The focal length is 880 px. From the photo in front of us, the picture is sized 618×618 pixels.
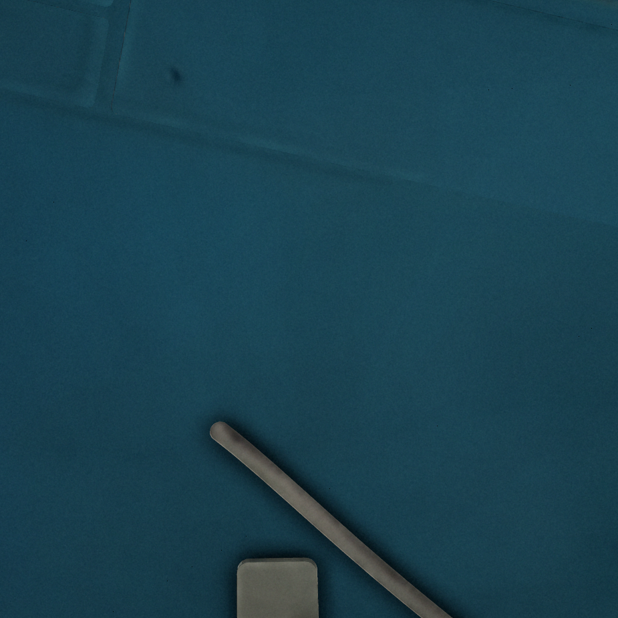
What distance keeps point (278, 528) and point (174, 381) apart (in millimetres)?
30

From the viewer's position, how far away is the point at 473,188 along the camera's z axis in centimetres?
14.0

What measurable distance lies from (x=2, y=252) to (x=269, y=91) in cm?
5.0

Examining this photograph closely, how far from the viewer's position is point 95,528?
0.491 ft

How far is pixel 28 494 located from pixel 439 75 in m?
0.096

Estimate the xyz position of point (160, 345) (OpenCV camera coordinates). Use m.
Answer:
(-0.024, 0.006, 0.145)

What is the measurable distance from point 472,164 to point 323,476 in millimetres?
57

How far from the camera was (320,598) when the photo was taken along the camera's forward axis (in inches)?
5.95

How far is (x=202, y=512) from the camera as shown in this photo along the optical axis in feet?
0.489

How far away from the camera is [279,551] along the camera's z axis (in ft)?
0.492

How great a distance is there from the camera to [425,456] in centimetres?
14.7

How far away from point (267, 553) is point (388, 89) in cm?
7.9

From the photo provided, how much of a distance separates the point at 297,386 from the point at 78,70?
61 millimetres

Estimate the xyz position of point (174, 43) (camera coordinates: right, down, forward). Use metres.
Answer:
(-0.021, -0.041, 0.138)

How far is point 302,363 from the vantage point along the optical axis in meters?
0.145

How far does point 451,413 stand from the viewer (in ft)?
0.478

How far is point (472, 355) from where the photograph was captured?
14.4cm

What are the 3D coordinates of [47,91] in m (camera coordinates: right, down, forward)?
(-0.041, -0.034, 0.139)
